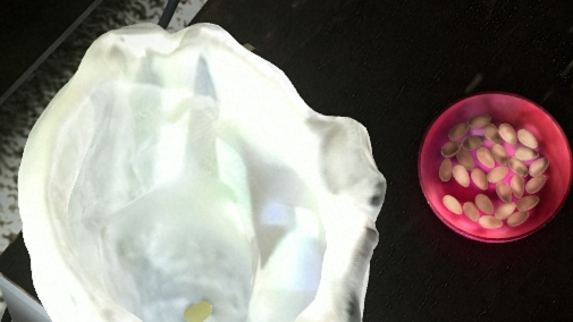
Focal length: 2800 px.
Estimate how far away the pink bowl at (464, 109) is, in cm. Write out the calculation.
True size ≈ 12.0 cm
Edges: (495, 90), (495, 242)
Apparent size = 242 - 90 = 152 px
Distance = focal length × true size / apparent size = 2800 × 12.0 / 152 = 221.1 cm
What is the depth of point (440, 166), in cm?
222.2
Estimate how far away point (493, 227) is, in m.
2.21
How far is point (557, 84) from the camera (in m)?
2.26
